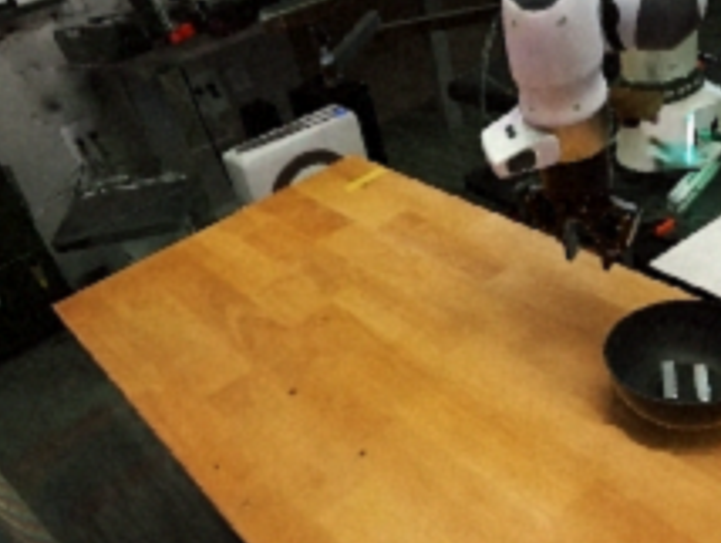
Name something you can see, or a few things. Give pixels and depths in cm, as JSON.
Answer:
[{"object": "black printer", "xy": [190, 11], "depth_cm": 250.7}, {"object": "black bowl", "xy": [628, 352], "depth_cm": 87.4}]

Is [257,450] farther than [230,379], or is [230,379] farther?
[230,379]

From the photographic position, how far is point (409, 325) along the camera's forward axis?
106.9 centimetres

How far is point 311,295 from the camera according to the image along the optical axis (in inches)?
46.97

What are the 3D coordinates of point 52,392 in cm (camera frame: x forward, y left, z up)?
(249.3, 90.9, -37.2)

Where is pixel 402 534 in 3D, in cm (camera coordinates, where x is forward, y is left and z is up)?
(78.1, -4.4, -26.3)

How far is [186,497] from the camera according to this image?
1.966 metres

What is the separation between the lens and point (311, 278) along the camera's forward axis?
1.233 meters

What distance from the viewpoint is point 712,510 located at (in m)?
0.705

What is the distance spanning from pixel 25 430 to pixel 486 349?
1804mm

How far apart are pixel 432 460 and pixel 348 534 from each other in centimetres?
12.2

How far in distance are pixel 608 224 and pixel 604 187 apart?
0.211ft

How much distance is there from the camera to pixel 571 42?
0.703m

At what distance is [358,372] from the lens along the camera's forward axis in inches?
39.88

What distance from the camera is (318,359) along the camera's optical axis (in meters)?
1.058

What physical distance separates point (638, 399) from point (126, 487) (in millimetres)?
1599
